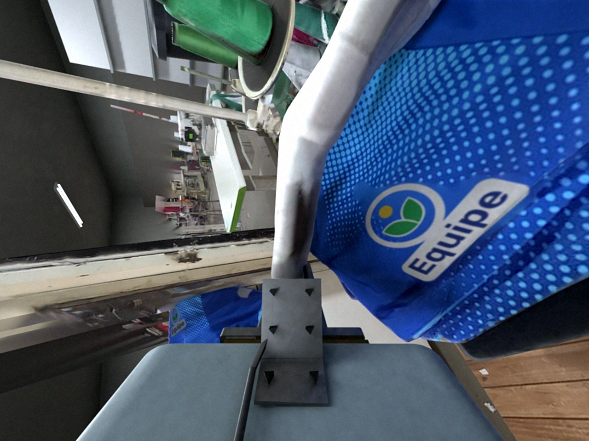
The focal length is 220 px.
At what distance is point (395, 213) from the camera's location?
0.542ft

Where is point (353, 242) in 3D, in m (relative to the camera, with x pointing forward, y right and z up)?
(0.206, 0.055, -0.021)

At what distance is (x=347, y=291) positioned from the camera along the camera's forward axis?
0.272m

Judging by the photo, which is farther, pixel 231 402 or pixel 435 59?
pixel 435 59

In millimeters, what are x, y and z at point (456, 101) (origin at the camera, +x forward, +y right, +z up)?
(125, 92, 68)

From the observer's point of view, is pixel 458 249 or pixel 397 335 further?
pixel 397 335

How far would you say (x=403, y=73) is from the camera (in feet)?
0.521

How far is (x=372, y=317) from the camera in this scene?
95.7cm

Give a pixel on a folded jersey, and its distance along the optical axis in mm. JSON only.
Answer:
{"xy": [492, 259], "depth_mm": 142}

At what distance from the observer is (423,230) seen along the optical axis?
15.4 centimetres

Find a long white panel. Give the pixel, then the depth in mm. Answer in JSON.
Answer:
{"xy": [319, 128], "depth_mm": 113}

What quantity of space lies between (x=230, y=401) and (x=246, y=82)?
316 mm

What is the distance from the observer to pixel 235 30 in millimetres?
210

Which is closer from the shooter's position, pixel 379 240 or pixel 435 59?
pixel 435 59

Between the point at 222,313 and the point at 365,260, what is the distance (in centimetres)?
66.6

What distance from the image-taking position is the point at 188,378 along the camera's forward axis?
3.57 inches

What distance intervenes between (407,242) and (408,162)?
0.058m

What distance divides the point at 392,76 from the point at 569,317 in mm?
216

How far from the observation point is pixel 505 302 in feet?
0.475

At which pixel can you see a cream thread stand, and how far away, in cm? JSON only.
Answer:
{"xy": [256, 112], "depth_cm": 30.1}
